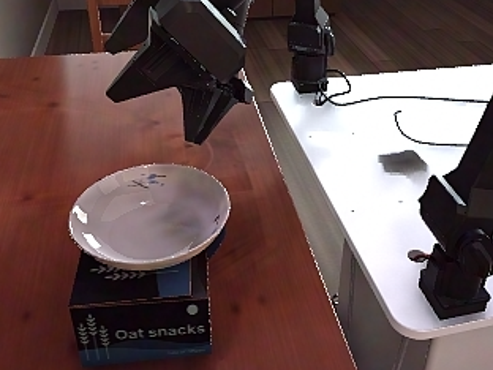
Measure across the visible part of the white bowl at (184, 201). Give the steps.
Actual size ≈ 17.4 cm
Edges: (69, 217), (227, 217)
Size in pixels = 227 - 69 = 158 px
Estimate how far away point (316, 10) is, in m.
1.077
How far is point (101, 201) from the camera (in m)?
0.687
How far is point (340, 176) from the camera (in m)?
0.938
